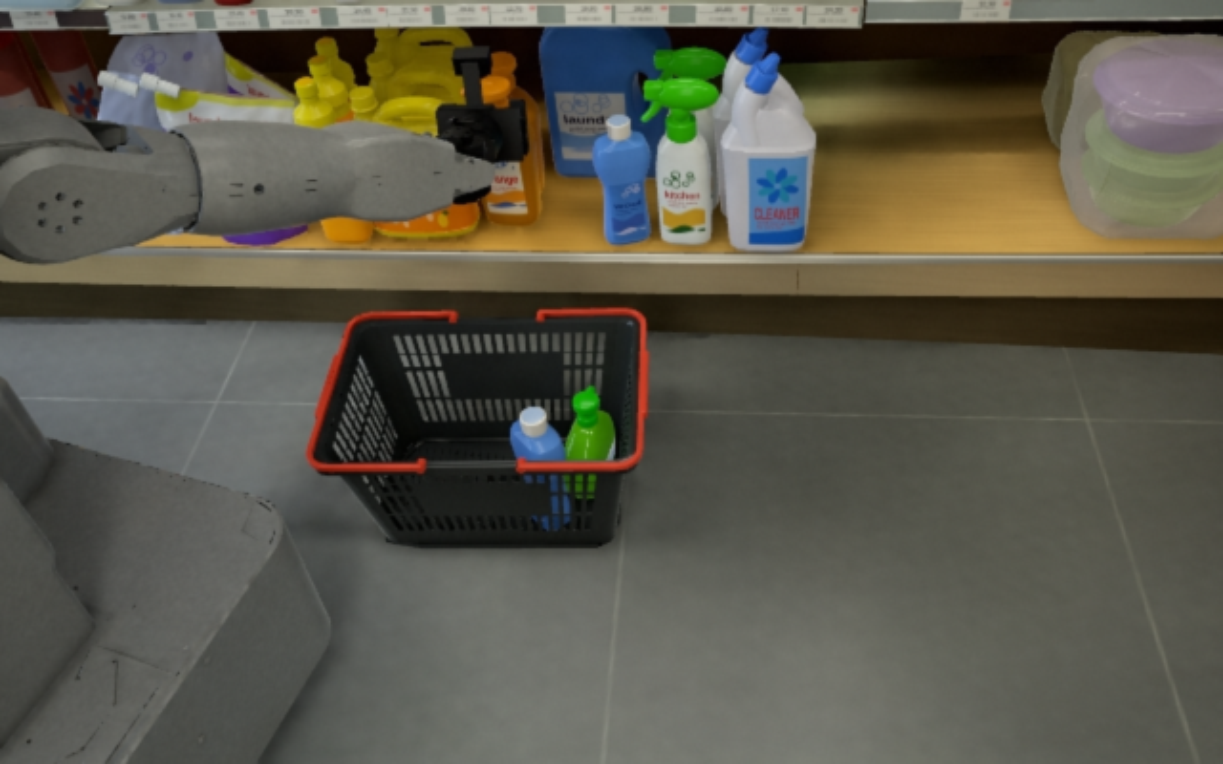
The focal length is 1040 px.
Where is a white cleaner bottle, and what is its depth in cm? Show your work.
Location: (761, 214)
Opposite edges: (724, 163), (811, 171)
Size in pixels = √((811 − 724)² + (171 − 163)²) = 87 px
True size ≈ 10.8 cm
Depth = focal length × true size ÷ size in pixels = 1040 × 10.8 ÷ 87 = 129.1 cm
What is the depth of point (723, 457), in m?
1.351
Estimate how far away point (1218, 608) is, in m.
1.157
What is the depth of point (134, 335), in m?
1.588
